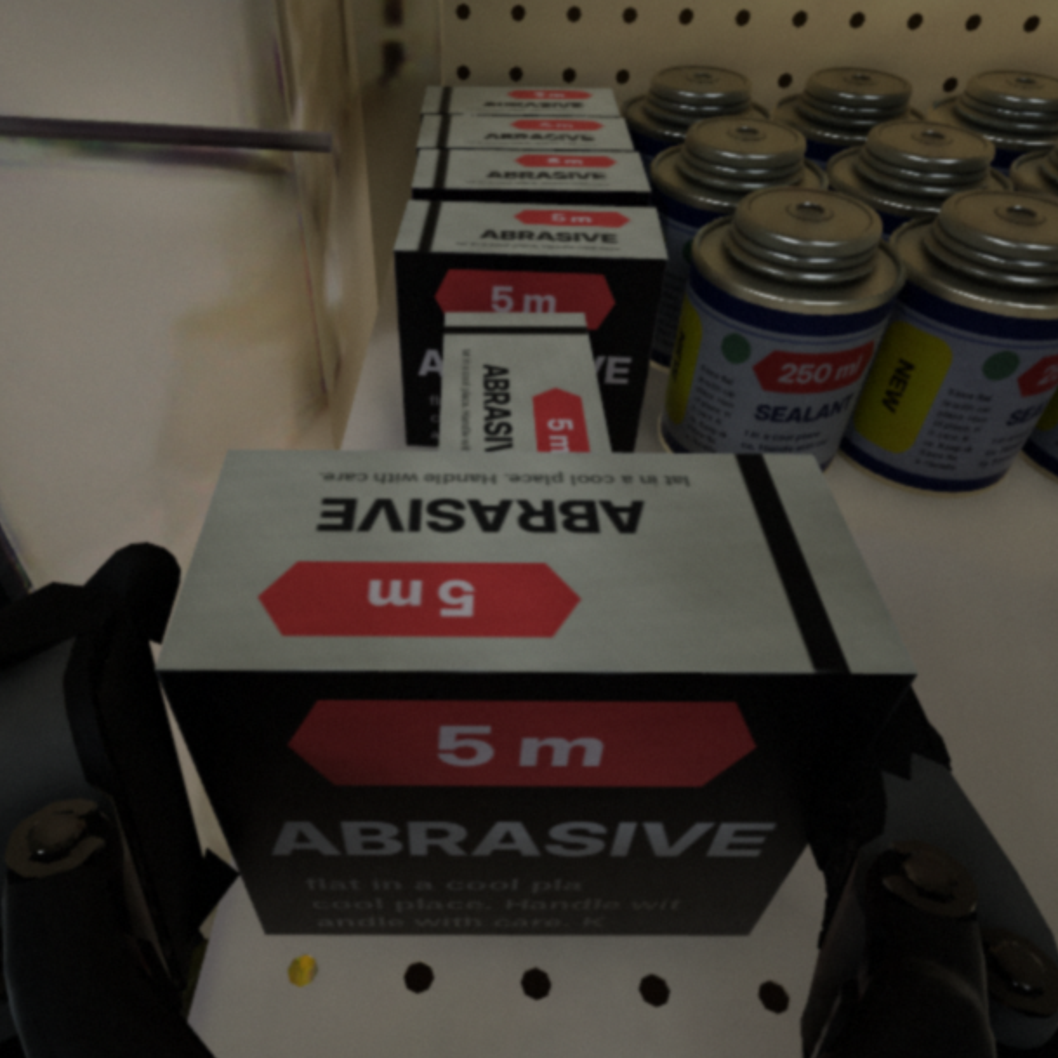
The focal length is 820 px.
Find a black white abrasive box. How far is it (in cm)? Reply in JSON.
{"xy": [424, 680], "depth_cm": 9.6}
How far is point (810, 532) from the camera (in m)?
0.11
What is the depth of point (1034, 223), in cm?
25.6
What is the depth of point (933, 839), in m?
0.10
